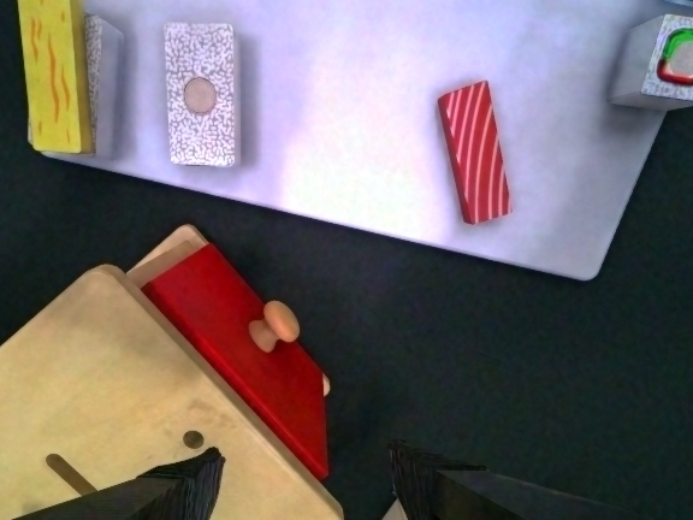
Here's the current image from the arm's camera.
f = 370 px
Give the depth of the white block at 209,86 relative to the camera. Measure in inches. 7.2 inches
I want to know how far the salmon slice at 483,166 is from the camera. Measure in inches. 8.6 inches
Compared with the rice block at 107,39, is the spot at 138,191 farther from the camera? yes
how far the rice block at 107,39 from the white sushi slice at 657,51
Measure in inches. 11.0 inches
Camera distance of the white sushi slice at 657,51 in inches? 8.0 inches
Estimate depth: the spot at 545,291. Measure in inches. 10.2 inches
Which is the more faraway one, the spot at 592,96 or the spot at 656,271? the spot at 656,271
From where this photo was taken, how far away is the spot at 557,123 in inches? 9.0 inches
